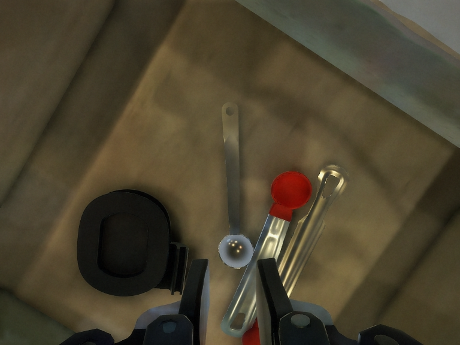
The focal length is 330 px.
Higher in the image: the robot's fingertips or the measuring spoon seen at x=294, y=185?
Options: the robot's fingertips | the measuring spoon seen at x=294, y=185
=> the measuring spoon seen at x=294, y=185
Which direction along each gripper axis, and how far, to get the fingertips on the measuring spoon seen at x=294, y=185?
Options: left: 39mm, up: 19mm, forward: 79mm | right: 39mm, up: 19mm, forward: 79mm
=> right: 39mm, up: 19mm, forward: 79mm
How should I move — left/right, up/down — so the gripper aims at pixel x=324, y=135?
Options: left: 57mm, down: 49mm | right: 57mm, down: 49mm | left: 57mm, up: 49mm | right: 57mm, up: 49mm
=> right: 57mm, up: 49mm
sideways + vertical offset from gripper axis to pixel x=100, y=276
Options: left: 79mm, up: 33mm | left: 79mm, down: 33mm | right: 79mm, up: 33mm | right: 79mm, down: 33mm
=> left: 79mm, down: 33mm
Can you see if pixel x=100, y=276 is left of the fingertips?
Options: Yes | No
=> Yes
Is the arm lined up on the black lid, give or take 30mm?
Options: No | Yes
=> No
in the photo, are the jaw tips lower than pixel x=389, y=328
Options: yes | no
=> no
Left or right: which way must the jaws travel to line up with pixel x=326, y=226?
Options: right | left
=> right
